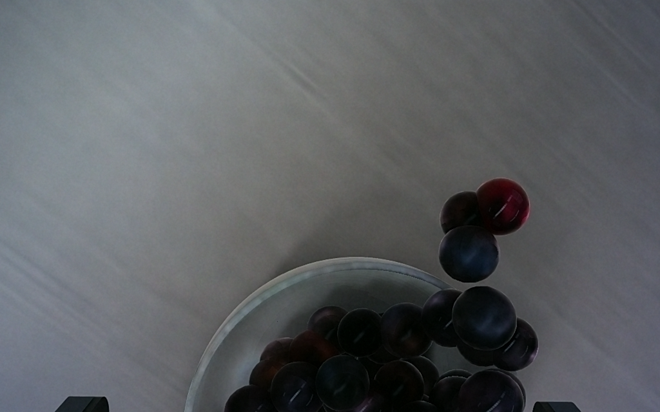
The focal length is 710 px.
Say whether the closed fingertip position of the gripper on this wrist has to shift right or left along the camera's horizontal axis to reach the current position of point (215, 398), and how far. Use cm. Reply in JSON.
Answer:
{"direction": "left", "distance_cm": 4.1}

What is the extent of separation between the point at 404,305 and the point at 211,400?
0.080 metres

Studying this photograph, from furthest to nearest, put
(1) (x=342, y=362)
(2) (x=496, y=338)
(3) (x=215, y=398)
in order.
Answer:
(3) (x=215, y=398) → (1) (x=342, y=362) → (2) (x=496, y=338)

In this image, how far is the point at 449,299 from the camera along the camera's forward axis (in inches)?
9.00

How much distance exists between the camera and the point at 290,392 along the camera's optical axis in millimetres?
235

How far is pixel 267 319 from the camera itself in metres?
0.276

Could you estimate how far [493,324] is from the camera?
0.662 feet

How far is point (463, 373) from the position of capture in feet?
0.820

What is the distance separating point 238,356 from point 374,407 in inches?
2.44

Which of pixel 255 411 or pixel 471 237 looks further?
pixel 255 411

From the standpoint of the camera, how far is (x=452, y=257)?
0.214 m

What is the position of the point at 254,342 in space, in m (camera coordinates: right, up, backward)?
(-0.030, -0.053, -0.278)

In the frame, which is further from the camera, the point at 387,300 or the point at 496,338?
the point at 387,300

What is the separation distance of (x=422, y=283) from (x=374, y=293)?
0.093 ft

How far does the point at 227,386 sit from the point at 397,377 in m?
0.069

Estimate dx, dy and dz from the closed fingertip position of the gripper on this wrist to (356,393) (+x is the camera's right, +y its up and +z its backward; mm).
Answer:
(10, -13, -78)

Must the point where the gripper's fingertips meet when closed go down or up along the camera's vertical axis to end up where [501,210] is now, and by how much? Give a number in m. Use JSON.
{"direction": "up", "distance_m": 0.046}

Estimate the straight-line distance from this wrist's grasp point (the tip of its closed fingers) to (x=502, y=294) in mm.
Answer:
81

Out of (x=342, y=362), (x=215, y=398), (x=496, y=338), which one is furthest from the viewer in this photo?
(x=215, y=398)

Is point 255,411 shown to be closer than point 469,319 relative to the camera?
No

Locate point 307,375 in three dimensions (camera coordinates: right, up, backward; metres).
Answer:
(-0.007, -0.057, -0.239)

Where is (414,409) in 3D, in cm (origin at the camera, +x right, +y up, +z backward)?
(2.7, -6.6, -23.0)

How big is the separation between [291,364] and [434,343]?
0.068 metres

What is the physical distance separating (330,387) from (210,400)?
2.22 inches

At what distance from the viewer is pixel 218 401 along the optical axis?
0.873 ft

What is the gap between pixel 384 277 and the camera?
0.268 metres

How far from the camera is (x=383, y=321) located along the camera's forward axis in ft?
0.799
